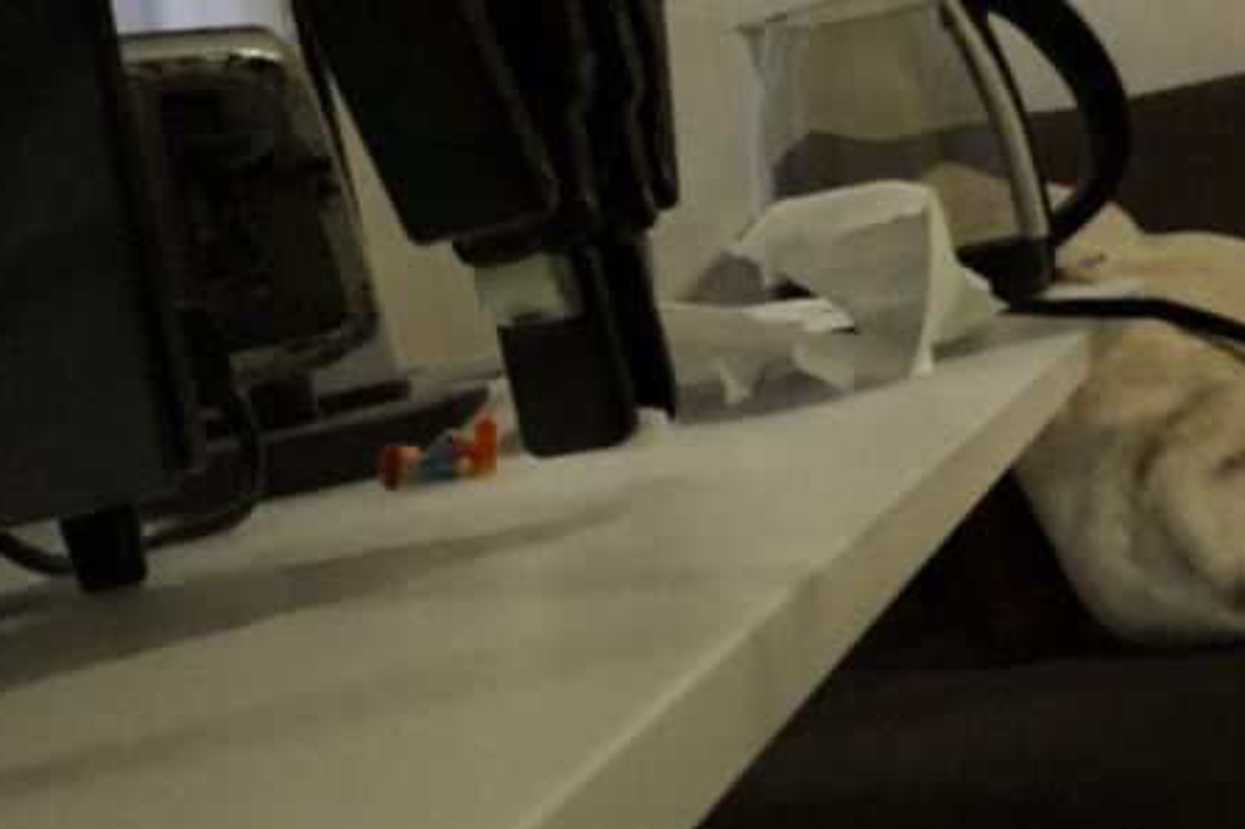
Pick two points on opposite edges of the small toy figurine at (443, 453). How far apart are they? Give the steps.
Real span ≈ 3.5 cm
Opposite edges: (380, 465), (499, 444)
Span in the image = √((499 − 380)² + (465 − 444)²) = 121 px
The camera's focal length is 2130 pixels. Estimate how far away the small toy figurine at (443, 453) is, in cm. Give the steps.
Depth = focal length × real span ÷ span in the image = 2130 × 3.5 ÷ 121 = 61.6 cm
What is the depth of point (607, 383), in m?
0.399
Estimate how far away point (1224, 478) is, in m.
1.685
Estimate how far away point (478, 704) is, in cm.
23.4
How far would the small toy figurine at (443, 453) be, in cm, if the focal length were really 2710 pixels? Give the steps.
Depth = focal length × real span ÷ span in the image = 2710 × 3.5 ÷ 121 = 78.4 cm
